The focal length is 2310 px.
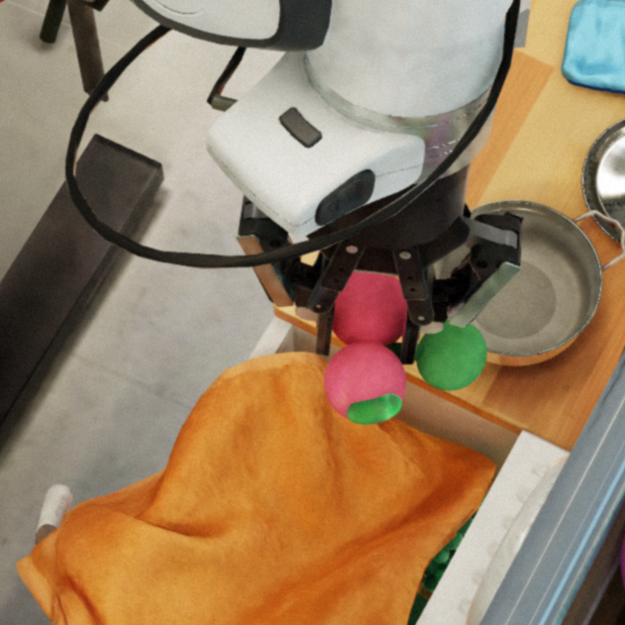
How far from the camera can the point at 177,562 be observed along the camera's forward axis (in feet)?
4.232

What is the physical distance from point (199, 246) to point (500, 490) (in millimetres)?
755

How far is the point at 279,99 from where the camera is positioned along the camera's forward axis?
100.6cm

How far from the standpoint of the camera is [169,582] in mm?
1289

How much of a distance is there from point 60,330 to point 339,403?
31.42 inches

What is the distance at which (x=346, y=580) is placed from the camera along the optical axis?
1276 millimetres

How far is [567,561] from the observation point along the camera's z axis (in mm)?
752

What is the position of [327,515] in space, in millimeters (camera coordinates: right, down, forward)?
(9, 118, 1338)

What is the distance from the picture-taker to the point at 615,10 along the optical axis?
142.1 cm

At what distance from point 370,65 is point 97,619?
43.1 centimetres

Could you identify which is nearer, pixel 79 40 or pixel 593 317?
pixel 593 317

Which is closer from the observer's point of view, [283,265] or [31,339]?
[283,265]

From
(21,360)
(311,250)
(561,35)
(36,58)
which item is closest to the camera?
(311,250)

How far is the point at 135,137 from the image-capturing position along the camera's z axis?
6.744ft

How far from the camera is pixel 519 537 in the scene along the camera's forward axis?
105.7 cm

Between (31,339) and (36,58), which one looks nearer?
(31,339)

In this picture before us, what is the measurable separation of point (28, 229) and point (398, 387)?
903 millimetres

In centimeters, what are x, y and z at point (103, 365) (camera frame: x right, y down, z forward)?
(-17.7, 4.5, 196.2)

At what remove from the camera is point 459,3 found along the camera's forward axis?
931 mm

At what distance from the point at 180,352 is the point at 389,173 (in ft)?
3.216

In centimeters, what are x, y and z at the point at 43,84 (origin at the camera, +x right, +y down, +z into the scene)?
(-24.2, -20.5, 207.9)

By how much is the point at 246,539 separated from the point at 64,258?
2.266 ft

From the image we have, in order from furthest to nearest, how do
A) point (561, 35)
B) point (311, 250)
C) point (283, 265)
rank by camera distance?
point (561, 35), point (283, 265), point (311, 250)
